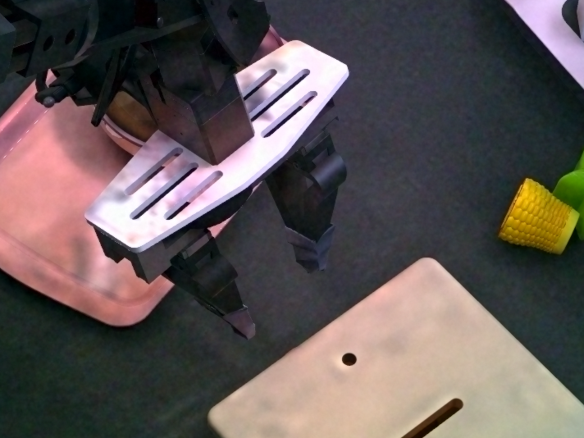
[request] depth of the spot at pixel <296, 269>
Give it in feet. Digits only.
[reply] 4.2
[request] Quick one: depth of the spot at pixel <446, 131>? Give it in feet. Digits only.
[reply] 4.3
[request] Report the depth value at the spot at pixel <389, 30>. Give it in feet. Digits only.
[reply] 4.5
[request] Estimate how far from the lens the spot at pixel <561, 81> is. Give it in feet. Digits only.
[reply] 4.4
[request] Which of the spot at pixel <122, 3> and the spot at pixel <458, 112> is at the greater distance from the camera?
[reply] spot at pixel <458, 112>
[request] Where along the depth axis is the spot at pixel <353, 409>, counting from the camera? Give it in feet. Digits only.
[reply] 3.6
